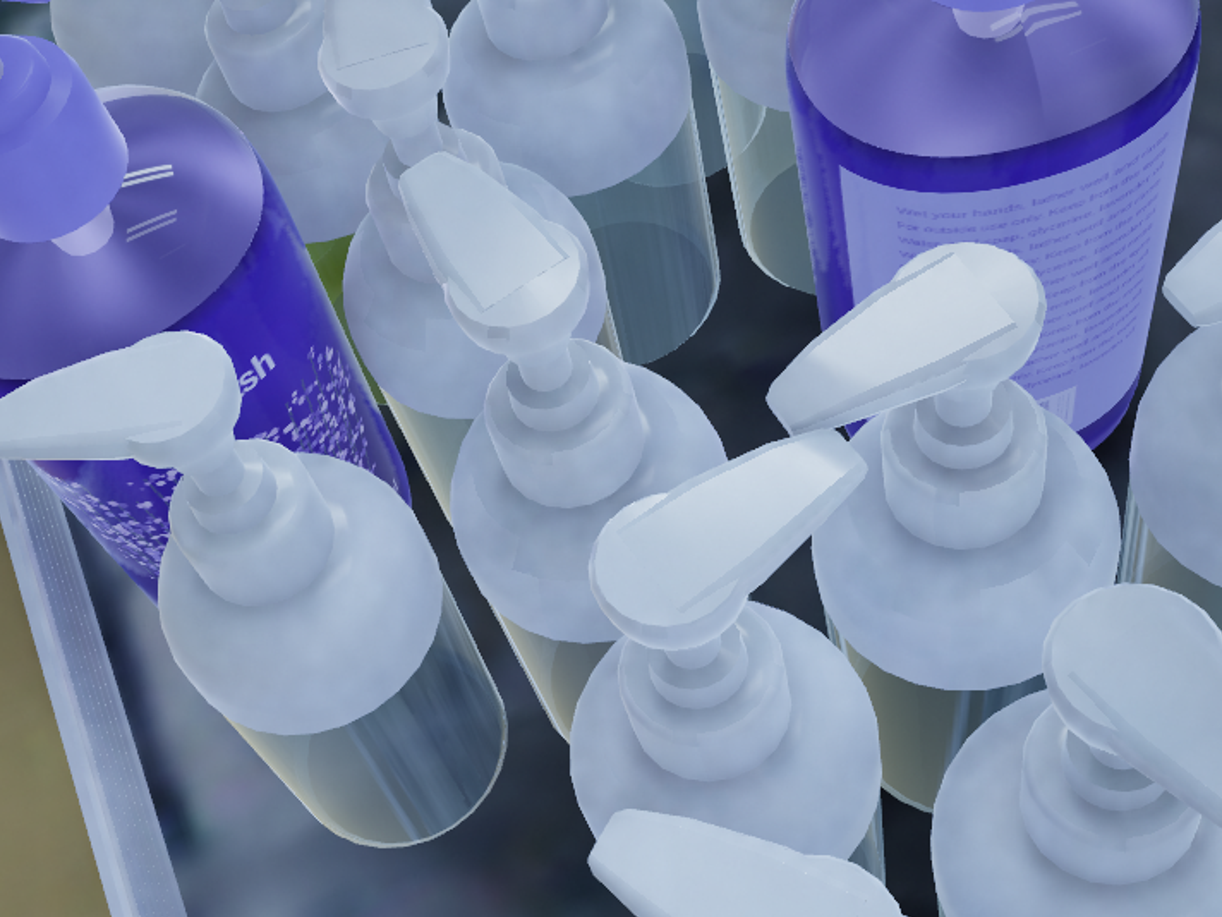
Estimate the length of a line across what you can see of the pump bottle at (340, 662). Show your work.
True size ≈ 5.0 cm
Edges: (236, 729), (450, 592)
Apparent size = √((450 - 236)² + (729 - 592)²) = 254 px
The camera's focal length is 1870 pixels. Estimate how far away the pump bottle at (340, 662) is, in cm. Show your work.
Distance from the camera = focal length · true size / apparent size = 1870 · 5.0 / 254 = 36.8 cm
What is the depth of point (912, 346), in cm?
27.6
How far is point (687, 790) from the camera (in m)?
0.309
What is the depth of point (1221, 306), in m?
0.271
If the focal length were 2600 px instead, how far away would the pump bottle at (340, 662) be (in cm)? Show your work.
Distance from the camera = focal length · true size / apparent size = 2600 · 5.0 / 254 = 51.2 cm
